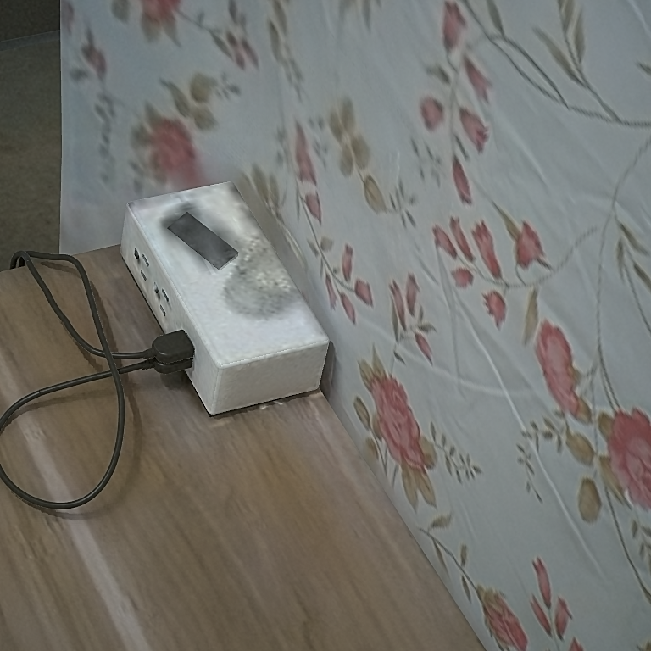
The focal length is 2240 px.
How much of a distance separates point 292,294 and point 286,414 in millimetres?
70

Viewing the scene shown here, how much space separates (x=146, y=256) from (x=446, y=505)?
249 millimetres

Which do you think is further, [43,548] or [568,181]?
[43,548]

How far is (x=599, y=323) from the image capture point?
100.1 centimetres

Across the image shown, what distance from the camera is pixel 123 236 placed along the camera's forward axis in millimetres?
1347

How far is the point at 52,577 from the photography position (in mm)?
1191

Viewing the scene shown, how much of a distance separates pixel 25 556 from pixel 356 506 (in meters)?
0.187

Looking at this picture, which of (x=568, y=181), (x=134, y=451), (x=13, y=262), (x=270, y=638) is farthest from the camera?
(x=13, y=262)

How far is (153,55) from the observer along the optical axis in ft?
4.556

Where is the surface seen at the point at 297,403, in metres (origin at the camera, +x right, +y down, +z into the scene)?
(-0.016, 0.045, 1.302)

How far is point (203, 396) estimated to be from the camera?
1.280 metres

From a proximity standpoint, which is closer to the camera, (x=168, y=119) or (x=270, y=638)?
(x=270, y=638)

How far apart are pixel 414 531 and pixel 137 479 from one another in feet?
0.513

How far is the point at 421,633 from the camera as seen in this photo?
3.933 feet

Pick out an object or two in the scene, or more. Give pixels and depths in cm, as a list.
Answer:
- black power cord (111, 362): 125.6 cm
- black cable (47, 291): 130.8 cm
- white power strip (234, 332): 126.9 cm
- black plug (180, 343): 127.5 cm

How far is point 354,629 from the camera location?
1195 mm

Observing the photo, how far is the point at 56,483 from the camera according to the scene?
123.6 cm

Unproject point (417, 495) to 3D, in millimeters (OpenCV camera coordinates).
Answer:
(50, 93, 1230)
